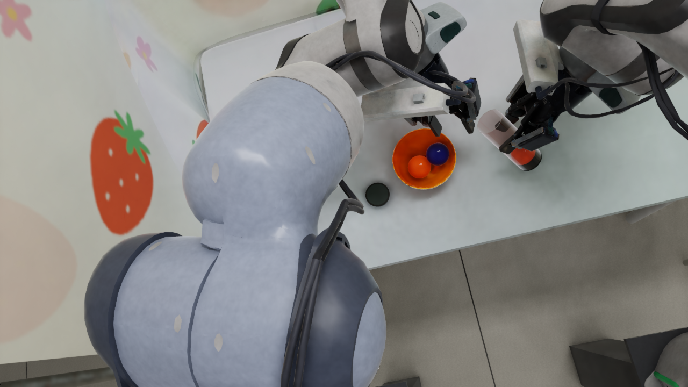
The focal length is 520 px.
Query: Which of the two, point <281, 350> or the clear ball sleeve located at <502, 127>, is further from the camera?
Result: My answer is the clear ball sleeve located at <502, 127>.
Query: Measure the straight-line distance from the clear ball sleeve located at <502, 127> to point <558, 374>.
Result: About 100.0 cm.
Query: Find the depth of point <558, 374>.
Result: Close to 151.2 cm.
